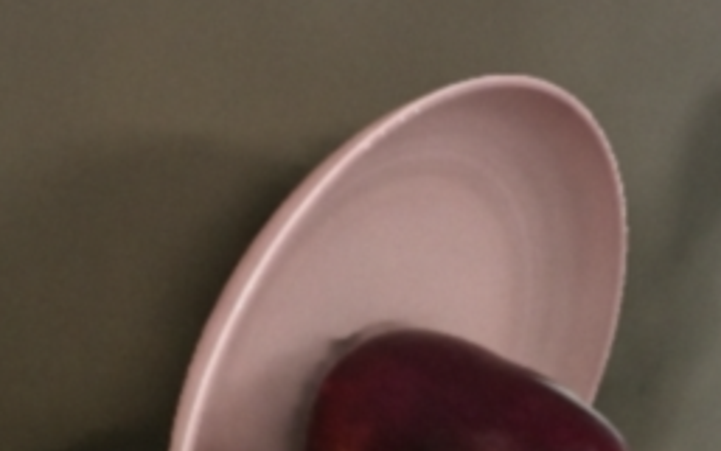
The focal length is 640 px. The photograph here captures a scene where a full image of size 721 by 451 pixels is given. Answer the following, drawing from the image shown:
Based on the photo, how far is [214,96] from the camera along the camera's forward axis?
7.88 inches

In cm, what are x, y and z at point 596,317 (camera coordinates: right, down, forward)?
(8.4, 3.8, 27.0)

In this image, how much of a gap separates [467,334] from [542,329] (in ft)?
0.135

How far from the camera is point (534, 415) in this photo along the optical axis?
0.155 m

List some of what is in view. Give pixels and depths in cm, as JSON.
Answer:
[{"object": "dark red apple", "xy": [427, 449], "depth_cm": 14.9}]

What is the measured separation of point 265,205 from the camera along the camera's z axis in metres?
0.225

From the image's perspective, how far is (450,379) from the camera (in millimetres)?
160

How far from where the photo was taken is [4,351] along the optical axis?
0.524 ft

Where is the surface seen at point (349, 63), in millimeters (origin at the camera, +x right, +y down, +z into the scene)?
(-8, -56, 242)

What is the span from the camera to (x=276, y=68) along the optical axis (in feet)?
0.712

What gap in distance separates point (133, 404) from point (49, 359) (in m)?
0.037

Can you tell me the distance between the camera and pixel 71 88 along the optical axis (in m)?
0.164

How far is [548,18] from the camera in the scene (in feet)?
1.090
